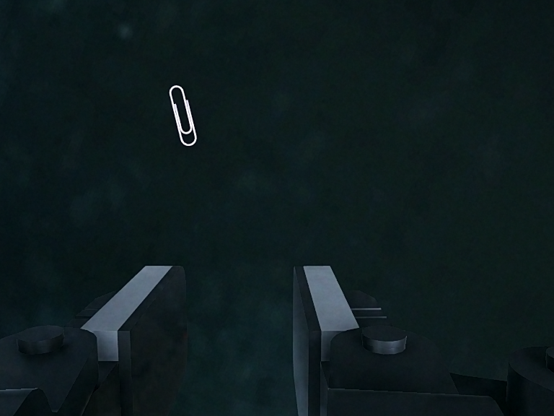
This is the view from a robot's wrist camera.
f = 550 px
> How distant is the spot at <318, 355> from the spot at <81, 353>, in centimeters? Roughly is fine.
3 centimeters.
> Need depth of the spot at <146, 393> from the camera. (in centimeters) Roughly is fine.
8 centimeters.
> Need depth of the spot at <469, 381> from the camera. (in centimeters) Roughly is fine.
6 centimeters.
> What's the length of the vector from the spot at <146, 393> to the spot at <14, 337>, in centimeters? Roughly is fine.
2 centimeters.
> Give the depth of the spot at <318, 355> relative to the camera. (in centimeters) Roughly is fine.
7 centimeters.
